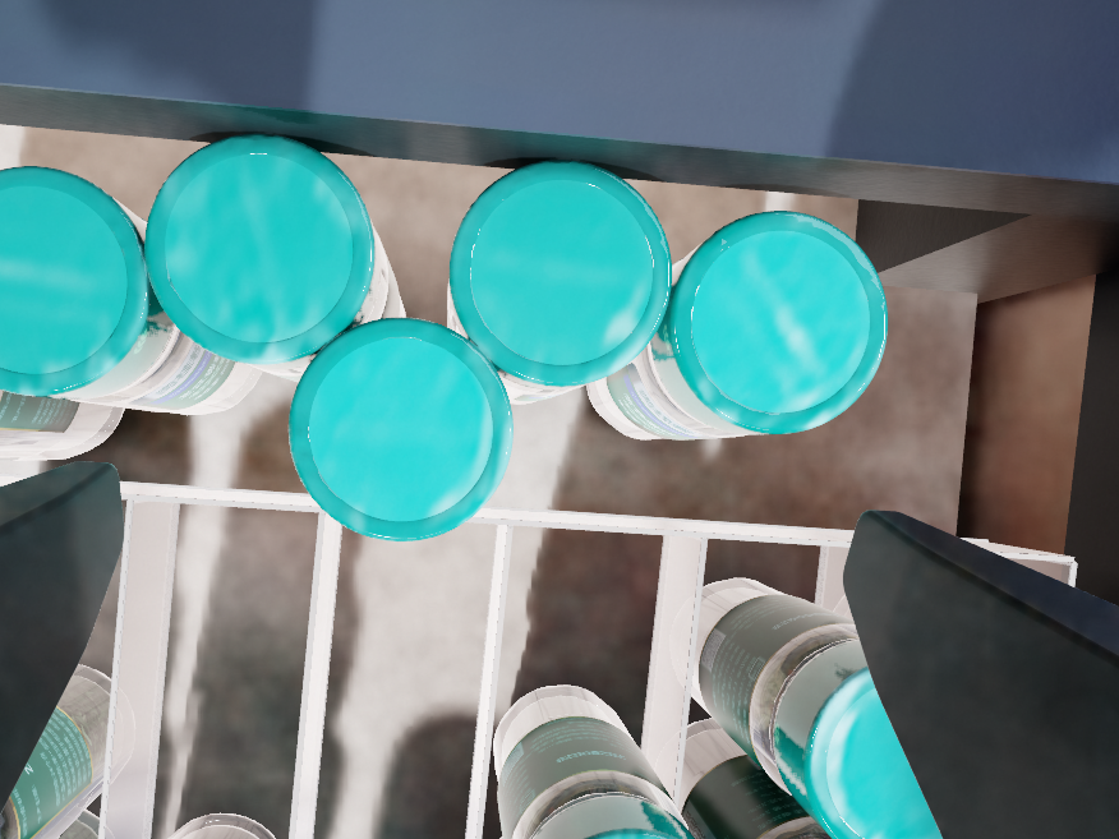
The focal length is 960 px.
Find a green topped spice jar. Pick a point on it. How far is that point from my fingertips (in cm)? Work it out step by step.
Where the fingertips would meet: pixel (494, 530), depth ≈ 11.4 cm
Green topped spice jar: pixel (397, 404), depth ≈ 17.6 cm
Ahead = object depth - fingertip depth = 17.6 - 11.4 = 6.2 cm
Right of the fingertips ≈ -1.8 cm
Down from the fingertips ≈ -2.1 cm
Straight-line distance = √(ahead² + right² + down²) = √(6.2² + (-1.8)² + (-2.1)²) = 6.8 cm
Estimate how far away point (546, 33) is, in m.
0.159
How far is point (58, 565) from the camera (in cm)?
9.4
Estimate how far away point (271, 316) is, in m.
0.174
